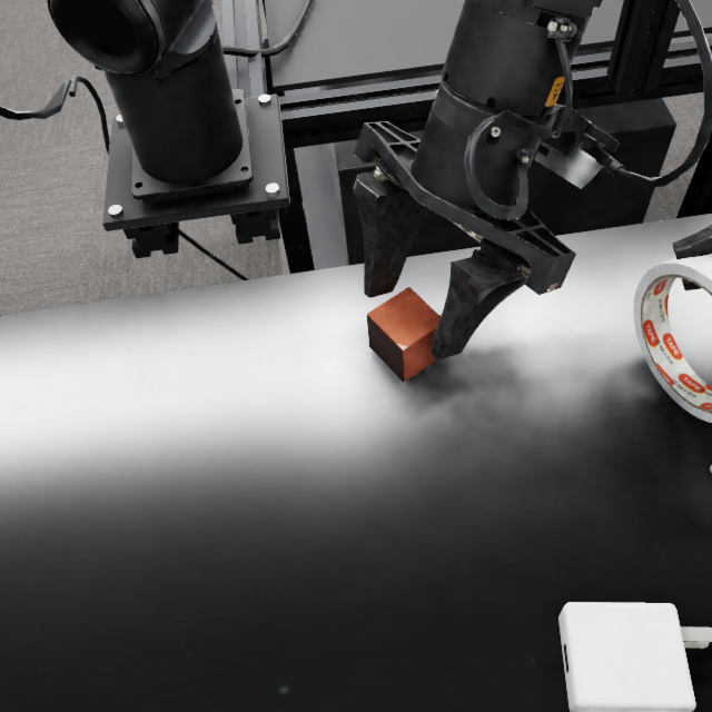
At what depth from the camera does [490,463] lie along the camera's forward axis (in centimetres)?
42.7

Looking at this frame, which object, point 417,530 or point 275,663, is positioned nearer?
point 275,663

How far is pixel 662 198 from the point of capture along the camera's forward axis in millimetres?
1519

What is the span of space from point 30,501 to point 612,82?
528 millimetres

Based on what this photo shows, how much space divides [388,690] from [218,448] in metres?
0.163

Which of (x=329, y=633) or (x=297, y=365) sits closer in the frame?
(x=329, y=633)

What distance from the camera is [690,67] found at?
0.611 m

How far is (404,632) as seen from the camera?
1.243 ft

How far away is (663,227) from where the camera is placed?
516mm

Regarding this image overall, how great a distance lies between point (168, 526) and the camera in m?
0.419

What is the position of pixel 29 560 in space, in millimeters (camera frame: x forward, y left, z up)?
(413, 177, -111)

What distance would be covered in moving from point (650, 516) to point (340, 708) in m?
0.188

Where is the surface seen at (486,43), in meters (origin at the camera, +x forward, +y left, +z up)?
(0.338, -0.058, 0.139)

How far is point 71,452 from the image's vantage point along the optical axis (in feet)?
1.473

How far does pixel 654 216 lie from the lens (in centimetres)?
116.1

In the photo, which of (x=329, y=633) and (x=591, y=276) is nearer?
(x=329, y=633)

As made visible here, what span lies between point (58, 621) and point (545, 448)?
0.909ft

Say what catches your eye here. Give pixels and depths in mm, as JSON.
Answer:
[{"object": "orange-red cube", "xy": [391, 327], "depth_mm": 441}]
